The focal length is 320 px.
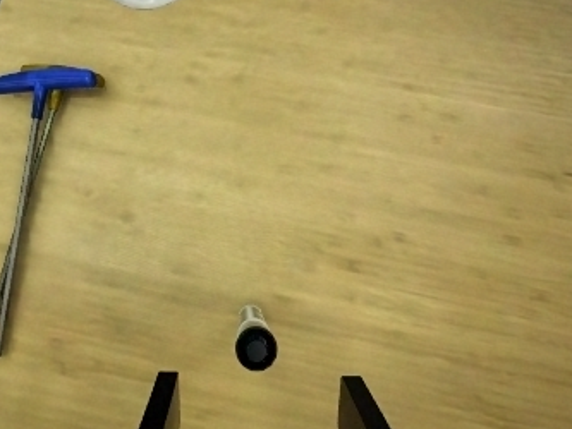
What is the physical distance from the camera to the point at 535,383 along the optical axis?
0.28 m

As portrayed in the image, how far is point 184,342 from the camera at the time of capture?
0.795ft

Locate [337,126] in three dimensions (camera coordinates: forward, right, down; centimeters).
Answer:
(29.7, 4.3, -8.1)

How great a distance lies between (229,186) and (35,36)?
250 millimetres

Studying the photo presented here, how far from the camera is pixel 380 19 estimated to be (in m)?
0.33

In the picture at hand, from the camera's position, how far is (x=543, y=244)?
300 millimetres

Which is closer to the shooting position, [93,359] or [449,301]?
[93,359]

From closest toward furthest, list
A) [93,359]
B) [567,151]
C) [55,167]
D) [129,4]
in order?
[93,359] → [55,167] → [129,4] → [567,151]

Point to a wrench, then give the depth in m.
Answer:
[57,100], 0.255 m

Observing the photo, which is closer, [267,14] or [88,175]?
[88,175]

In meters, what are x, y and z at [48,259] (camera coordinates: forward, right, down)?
(0.237, -0.199, 0.038)

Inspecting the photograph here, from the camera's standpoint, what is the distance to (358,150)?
0.29 m

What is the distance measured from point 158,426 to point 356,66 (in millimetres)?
319

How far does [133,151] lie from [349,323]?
0.23 m

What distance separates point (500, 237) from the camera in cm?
29.6

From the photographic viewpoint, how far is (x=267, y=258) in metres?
0.26

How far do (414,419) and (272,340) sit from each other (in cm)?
17.9

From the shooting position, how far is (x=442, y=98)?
0.32 metres
